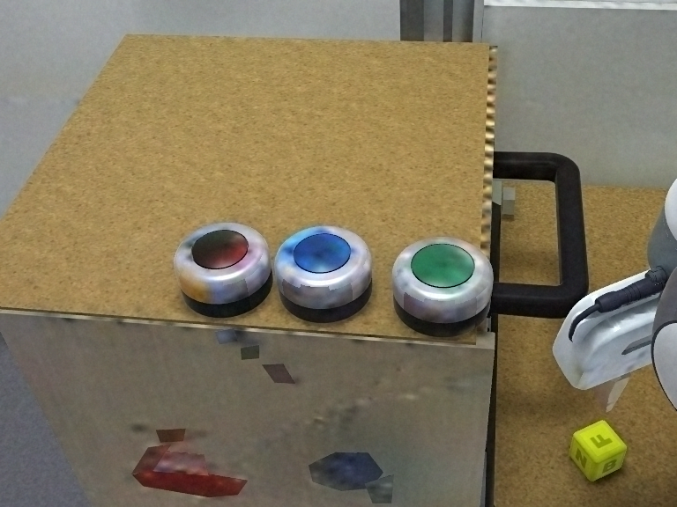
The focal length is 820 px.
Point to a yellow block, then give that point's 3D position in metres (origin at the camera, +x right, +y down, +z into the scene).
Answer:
(605,455), at (0.228, 0.173, 0.707)

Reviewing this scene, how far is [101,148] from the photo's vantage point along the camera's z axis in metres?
0.781

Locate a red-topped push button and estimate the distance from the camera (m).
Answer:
(242, 285), 0.591 m

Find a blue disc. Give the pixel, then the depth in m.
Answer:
(307, 252), 0.596 m

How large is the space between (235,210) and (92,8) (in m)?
0.880

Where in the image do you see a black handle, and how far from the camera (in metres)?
[570, 229], 0.737 metres

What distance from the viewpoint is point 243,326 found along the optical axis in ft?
1.983

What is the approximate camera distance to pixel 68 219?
2.318 feet

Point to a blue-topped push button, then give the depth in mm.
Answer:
(319, 294), 577 mm

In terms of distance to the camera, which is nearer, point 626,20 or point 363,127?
point 363,127

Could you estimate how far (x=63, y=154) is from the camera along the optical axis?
30.64 inches

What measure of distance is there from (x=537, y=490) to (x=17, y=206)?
0.521 m

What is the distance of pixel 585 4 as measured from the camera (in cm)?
87.2

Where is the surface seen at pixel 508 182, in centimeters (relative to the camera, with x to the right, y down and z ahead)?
(21.3, -8.9, 103.6)

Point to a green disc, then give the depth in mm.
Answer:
[454, 273], 571 mm

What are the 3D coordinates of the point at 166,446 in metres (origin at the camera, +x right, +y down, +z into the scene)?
(-0.153, 0.171, 0.731)

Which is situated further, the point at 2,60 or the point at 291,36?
the point at 2,60

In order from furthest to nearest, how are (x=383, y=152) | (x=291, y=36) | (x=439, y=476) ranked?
(x=291, y=36)
(x=383, y=152)
(x=439, y=476)

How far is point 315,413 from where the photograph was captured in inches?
26.03

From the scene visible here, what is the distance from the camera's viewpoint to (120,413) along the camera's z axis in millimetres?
705

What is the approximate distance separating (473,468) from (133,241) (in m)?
0.337

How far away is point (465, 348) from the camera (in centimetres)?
57.9

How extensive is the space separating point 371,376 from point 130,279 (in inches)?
8.02
